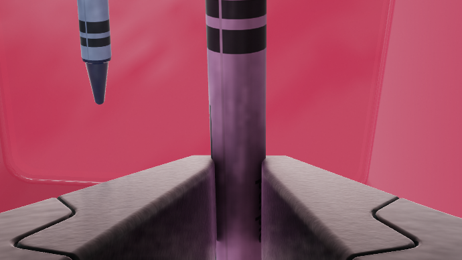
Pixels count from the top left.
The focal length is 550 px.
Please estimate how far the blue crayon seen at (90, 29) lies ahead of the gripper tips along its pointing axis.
Approx. 7 centimeters.
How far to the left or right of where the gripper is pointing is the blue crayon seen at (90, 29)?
Left: 4 centimeters.
